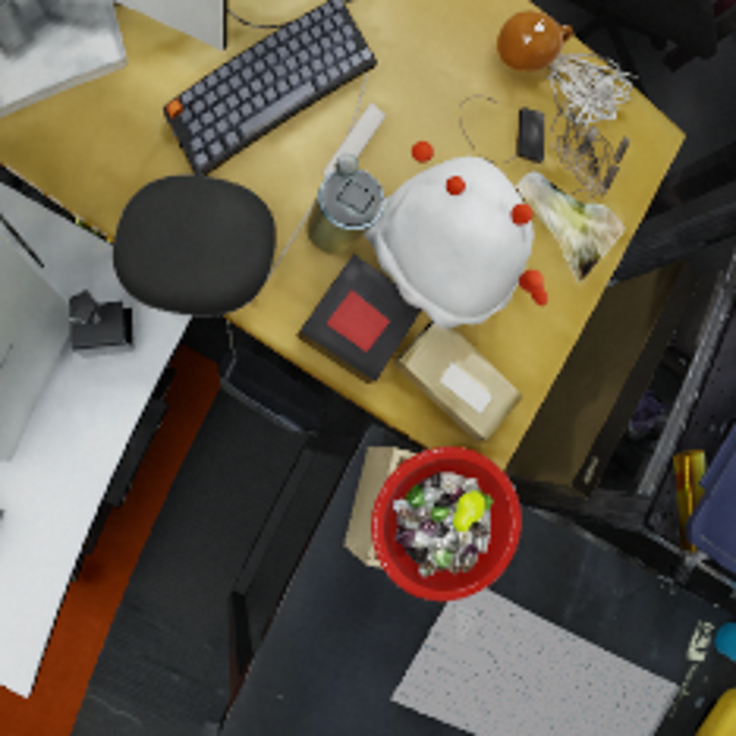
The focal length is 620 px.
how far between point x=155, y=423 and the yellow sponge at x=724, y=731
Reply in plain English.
Around 1105mm, point to point.
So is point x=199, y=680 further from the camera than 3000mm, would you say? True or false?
False
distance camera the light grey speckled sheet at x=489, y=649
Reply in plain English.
That's 838mm.
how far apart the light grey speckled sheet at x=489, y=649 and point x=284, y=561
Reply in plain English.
774mm or so.
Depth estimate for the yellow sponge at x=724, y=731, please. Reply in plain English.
I'd say 839mm.
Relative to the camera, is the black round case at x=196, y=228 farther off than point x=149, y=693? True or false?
False
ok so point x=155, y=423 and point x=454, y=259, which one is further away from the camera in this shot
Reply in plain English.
Point x=155, y=423 sits farther back.
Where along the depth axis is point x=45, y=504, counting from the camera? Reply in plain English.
809mm or so.
